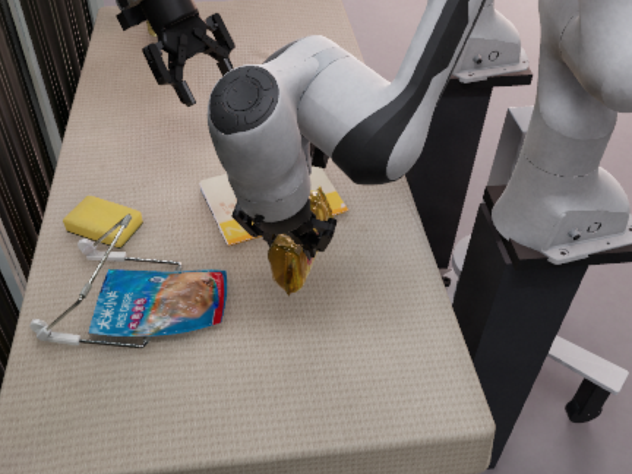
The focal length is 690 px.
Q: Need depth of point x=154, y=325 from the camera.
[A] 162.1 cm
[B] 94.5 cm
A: [B]
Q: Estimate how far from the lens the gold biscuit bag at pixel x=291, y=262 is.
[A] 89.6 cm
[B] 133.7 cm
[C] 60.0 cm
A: [A]
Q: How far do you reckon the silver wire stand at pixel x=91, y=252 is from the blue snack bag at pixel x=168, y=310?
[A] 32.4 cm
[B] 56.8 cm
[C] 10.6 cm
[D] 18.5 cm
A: [D]
